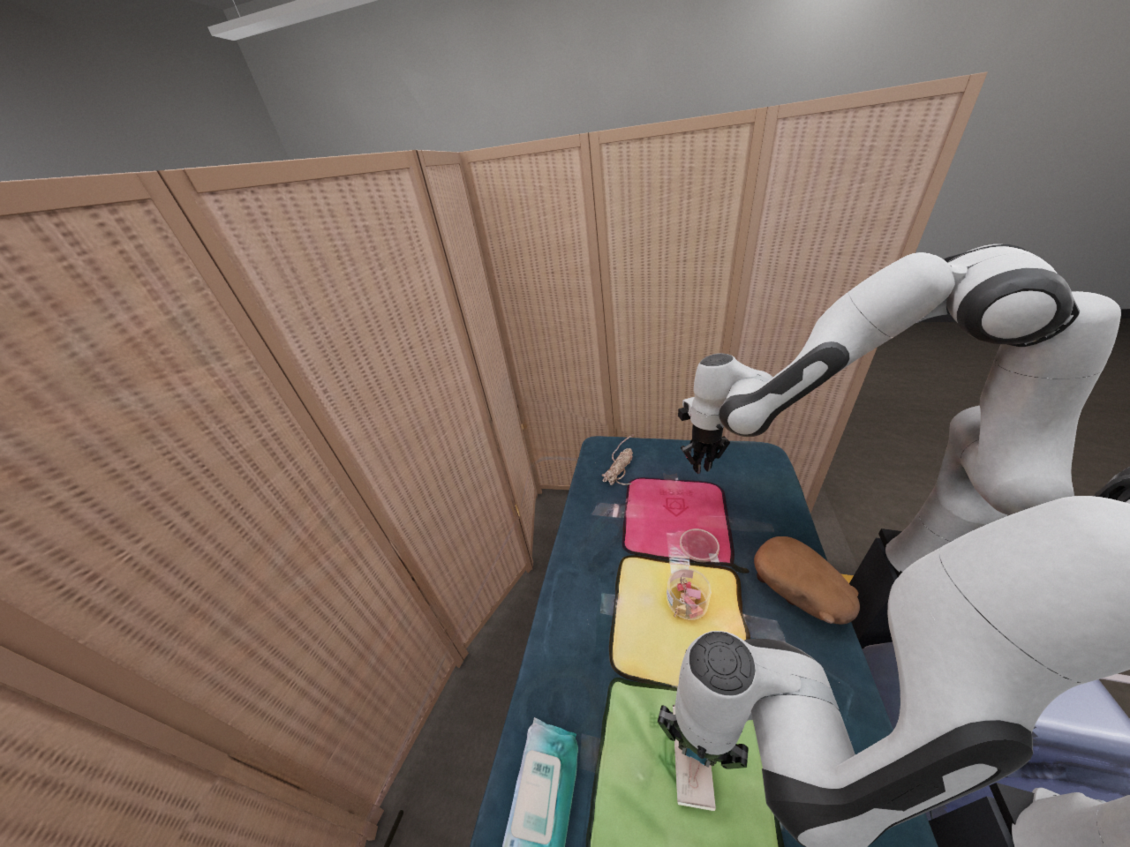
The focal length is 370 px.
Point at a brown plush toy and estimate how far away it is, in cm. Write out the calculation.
Location: (800, 588)
Edge pixels: (791, 604), (825, 559)
Size in pixels = sqrt((825 - 791)^2 + (604 - 559)^2) = 56 px
Physical size ≈ 12.5 cm
Depth = focal length * physical size / size in pixels = 370 * 12.5 / 56 = 82.6 cm
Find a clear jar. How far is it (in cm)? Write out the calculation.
Location: (699, 607)
Edge pixels: (683, 618), (693, 568)
Size in pixels = sqrt((693 - 683)^2 + (618 - 568)^2) = 51 px
Physical size ≈ 11.2 cm
Depth = focal length * physical size / size in pixels = 370 * 11.2 / 51 = 81.3 cm
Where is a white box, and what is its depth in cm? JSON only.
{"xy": [701, 798], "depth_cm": 60.1}
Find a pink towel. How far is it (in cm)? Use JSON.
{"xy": [660, 506], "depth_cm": 112.5}
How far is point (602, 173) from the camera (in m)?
1.267
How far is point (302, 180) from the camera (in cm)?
72.2
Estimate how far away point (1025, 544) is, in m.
0.278
